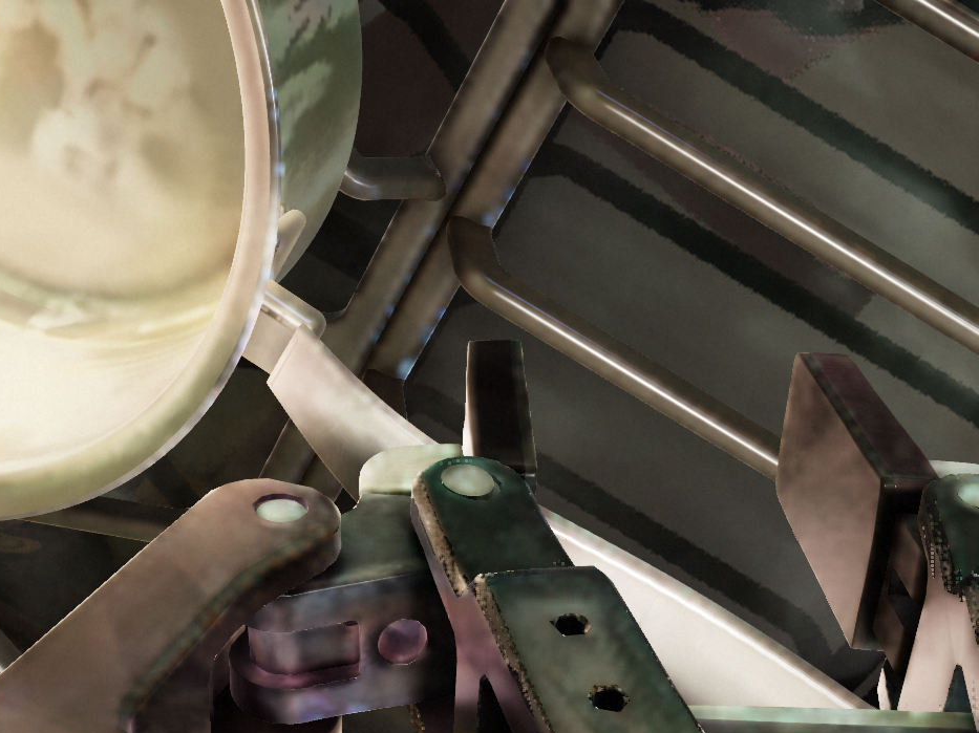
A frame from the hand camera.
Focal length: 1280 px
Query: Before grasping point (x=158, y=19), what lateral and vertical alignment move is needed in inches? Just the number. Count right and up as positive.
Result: (-3.8, 0.9)
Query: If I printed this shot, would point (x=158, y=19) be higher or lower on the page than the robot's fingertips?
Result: higher
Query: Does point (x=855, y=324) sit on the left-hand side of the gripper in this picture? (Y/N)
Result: N
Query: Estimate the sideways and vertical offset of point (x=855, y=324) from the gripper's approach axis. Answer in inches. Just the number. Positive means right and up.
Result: (3.8, -2.7)
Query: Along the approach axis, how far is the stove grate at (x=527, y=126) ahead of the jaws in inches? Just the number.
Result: 7.0
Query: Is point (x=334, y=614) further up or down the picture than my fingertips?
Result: down
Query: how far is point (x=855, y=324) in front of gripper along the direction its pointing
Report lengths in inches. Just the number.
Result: 7.6
